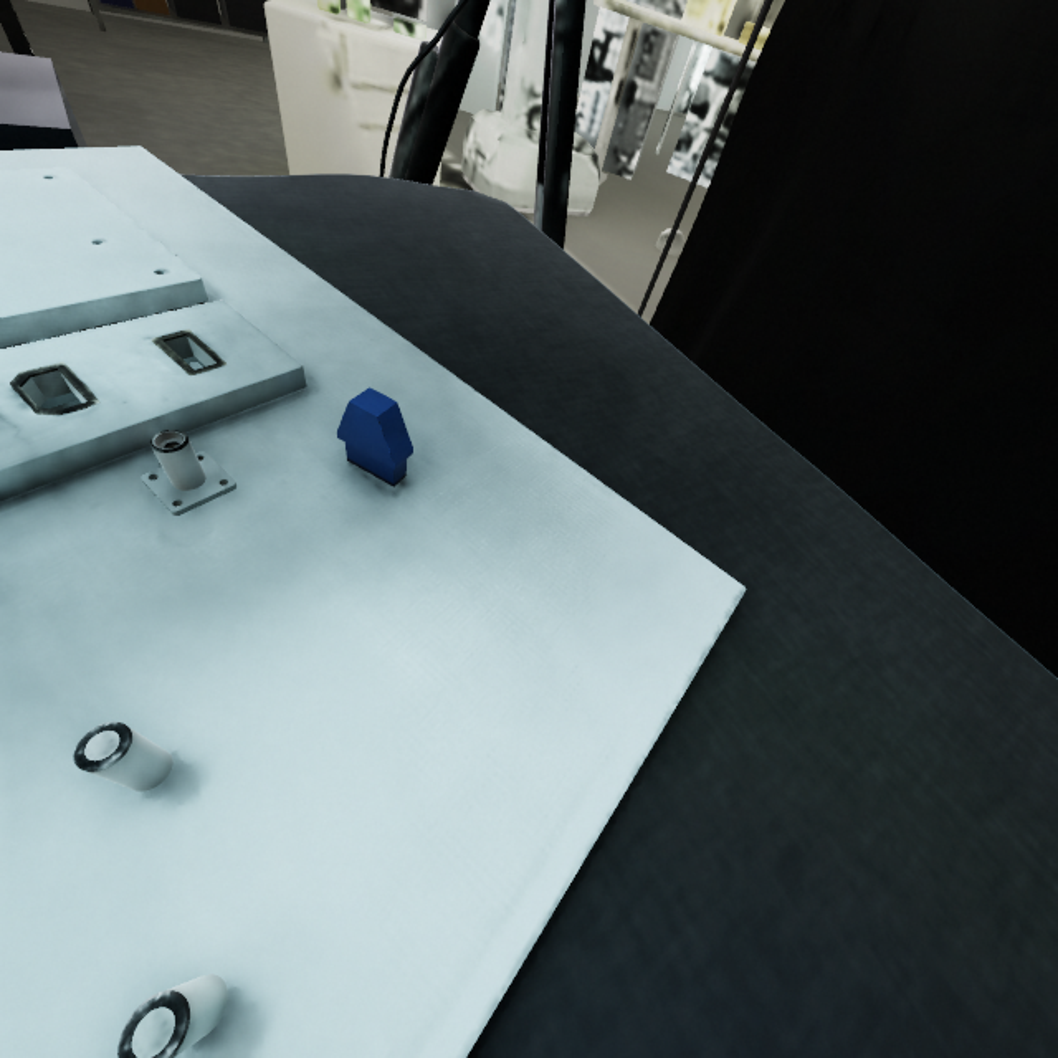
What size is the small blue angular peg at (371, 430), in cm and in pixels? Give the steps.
True span ~ 2.2 cm
Opposite edges: (343, 415), (412, 454)
Span in pixels = sqrt((412 - 343)**2 + (454 - 415)**2) = 79 px
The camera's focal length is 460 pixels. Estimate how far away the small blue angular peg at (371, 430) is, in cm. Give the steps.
Depth = focal length * true span / span in pixels = 460 * 2.2 / 79 = 12.8 cm
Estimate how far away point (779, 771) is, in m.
0.12
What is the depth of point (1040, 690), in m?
0.16
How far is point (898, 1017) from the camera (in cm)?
9.8
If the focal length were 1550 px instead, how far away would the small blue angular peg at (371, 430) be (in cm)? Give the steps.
Depth = focal length * true span / span in pixels = 1550 * 2.2 / 79 = 43.2 cm
